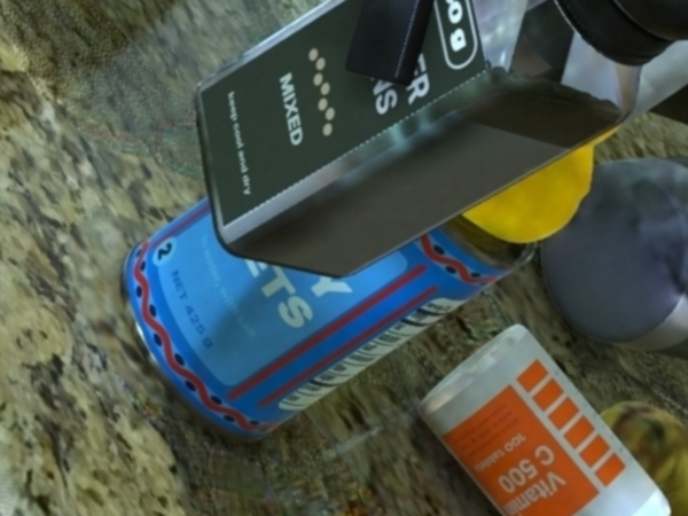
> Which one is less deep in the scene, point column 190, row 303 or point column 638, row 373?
point column 190, row 303
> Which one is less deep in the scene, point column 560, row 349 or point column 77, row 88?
point column 77, row 88
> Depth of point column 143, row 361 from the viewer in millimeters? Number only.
1032
